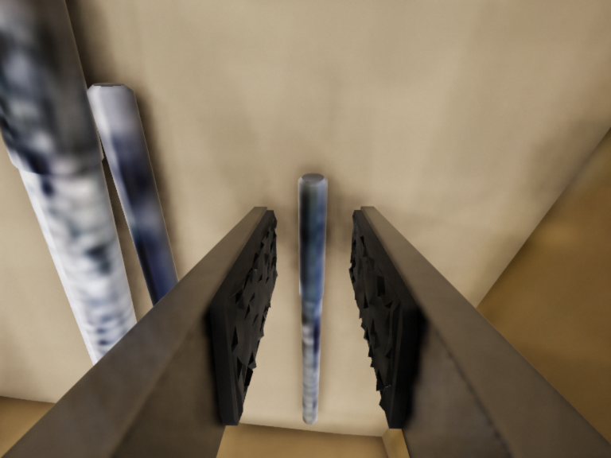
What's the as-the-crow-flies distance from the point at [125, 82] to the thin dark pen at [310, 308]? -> 86 mm
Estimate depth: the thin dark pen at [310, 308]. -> 107 mm
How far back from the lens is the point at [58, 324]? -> 128 mm
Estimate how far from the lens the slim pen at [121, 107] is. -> 72 mm
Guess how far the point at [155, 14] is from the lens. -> 69 mm
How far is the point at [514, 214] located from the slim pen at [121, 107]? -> 114 mm
